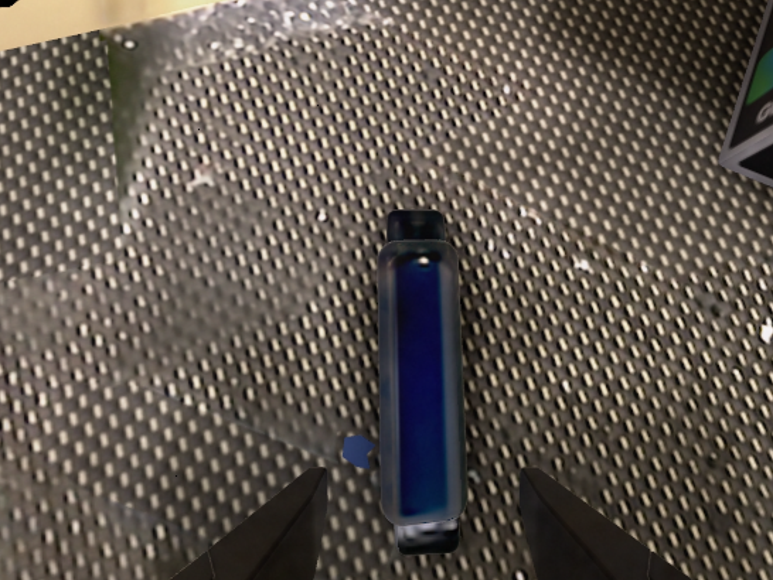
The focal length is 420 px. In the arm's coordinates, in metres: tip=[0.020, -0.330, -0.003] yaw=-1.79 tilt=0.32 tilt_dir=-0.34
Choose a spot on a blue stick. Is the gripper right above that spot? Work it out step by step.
Blue stick: pixel (426, 408)
Where the gripper would land: (416, 455)
Gap right in the image ≈ 0.003 m
Gap up in the image ≈ 0.014 m
Image right, in the arm's axes = (cos(yaw), sin(yaw)) = (cos(-1.79), sin(-1.79)) = (-0.217, -0.976)
Image up, in the arm's axes = (-sin(yaw), cos(yaw)) = (0.976, -0.217)
Move = gap right × image right + gap up × image up = 0.003 × (-0.217, -0.976) + 0.014 × (0.976, -0.217) = (0.013, -0.006) m
Goal = tip + move = (0.020, -0.330) + (0.013, -0.006) = (0.033, -0.336) m
Length of the move = √(0.013² + (-0.006)²) = 0.014 m
Lined up (within 0.02 m)? 0.014 < 0.02, so yes
